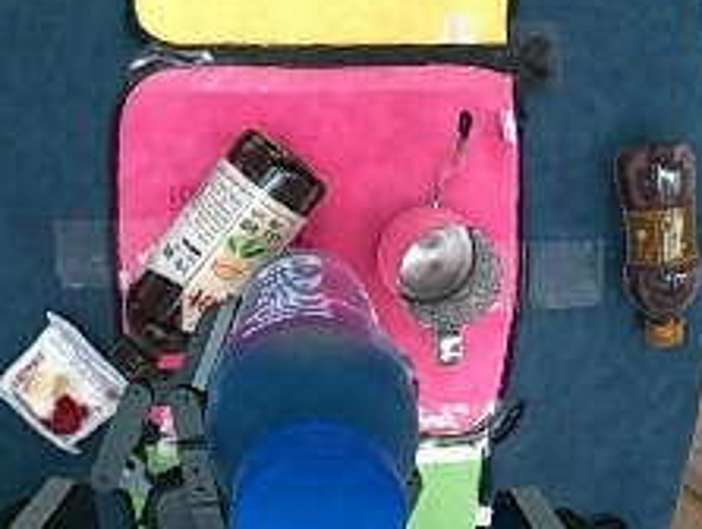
| estimated depth of the soda bottle near (659, 212) | 36 cm |
| the steel pitcher near (445, 262) vs the blue drink bottle near (294, 357) farther | The steel pitcher |
| camera proximity the spot at pixel (162, 136) vs the spot at pixel (530, 511) | The spot at pixel (530, 511) |
| depth reading for the spot at pixel (335, 206) | 40 cm |
